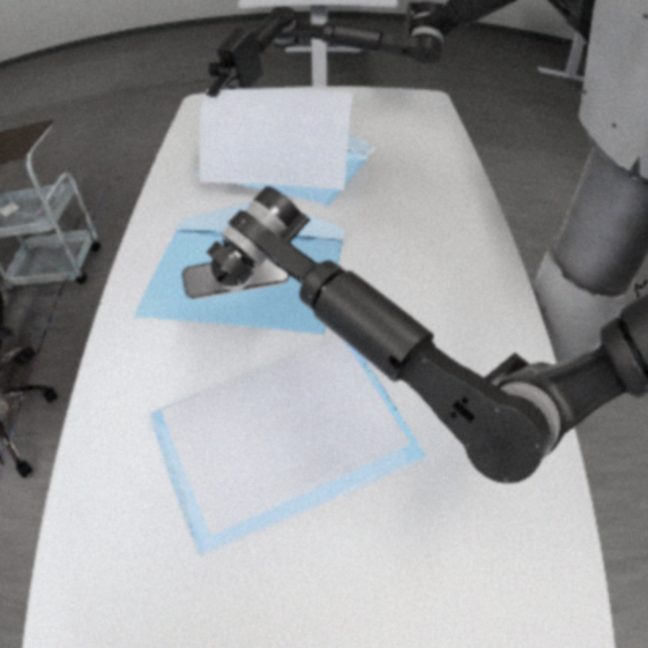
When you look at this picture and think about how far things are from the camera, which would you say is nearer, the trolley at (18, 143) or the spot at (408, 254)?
spot at (408, 254)
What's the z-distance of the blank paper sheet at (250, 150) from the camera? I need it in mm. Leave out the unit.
1014
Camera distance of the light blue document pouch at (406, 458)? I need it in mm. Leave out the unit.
682
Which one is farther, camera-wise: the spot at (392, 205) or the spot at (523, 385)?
spot at (392, 205)
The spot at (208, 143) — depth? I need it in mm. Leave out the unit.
1018
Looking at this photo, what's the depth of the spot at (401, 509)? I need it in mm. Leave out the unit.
637
